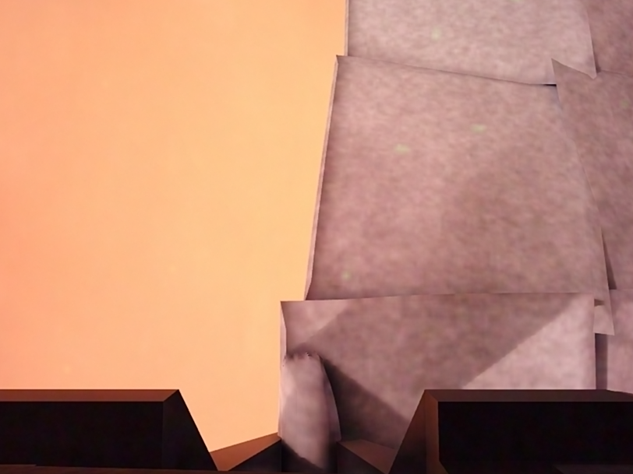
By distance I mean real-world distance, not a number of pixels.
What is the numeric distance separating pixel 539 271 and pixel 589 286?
13 millimetres

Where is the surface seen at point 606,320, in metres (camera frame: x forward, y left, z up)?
(0.133, -0.076, -0.022)

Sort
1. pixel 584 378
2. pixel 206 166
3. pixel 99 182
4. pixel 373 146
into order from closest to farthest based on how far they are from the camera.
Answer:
pixel 584 378
pixel 373 146
pixel 99 182
pixel 206 166

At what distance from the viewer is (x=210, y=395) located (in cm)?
53.7

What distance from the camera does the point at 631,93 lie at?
16.5cm

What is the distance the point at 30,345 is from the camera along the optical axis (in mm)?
489

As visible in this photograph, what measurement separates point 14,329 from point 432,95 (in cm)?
48.3

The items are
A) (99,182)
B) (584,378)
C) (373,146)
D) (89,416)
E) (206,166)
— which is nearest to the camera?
(89,416)

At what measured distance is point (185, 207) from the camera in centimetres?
54.2

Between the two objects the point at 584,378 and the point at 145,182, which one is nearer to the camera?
the point at 584,378

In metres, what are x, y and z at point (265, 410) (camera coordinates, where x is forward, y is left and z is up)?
(0.553, 0.056, -0.191)

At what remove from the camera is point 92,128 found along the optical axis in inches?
20.42

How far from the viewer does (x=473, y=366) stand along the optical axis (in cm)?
12.8

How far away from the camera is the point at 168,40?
548 mm

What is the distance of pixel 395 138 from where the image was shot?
152 mm

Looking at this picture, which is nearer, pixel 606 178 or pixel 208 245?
pixel 606 178

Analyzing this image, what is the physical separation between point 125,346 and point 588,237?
0.48 metres

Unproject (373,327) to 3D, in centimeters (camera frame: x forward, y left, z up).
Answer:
(12.7, -1.4, -2.3)

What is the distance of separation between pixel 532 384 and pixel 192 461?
0.10 metres

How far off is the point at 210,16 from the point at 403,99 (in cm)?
47.7

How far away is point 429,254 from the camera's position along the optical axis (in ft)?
0.45

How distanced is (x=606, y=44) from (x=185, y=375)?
48.0 centimetres

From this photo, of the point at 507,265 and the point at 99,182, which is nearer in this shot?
the point at 507,265
